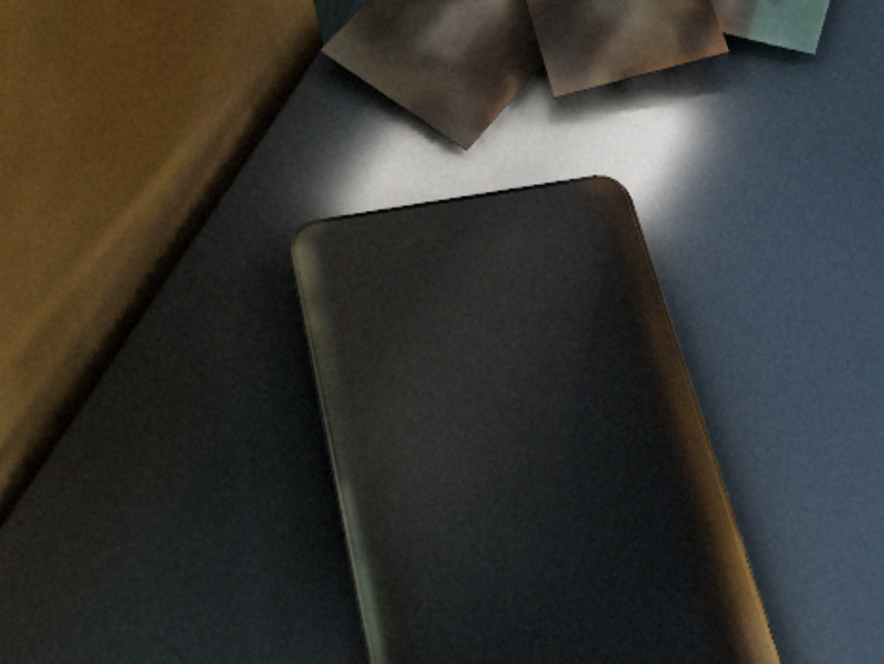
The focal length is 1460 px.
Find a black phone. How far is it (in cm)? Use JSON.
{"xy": [485, 381], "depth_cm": 30.9}
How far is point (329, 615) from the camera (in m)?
0.299
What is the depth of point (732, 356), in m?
0.324
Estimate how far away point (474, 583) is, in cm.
28.8
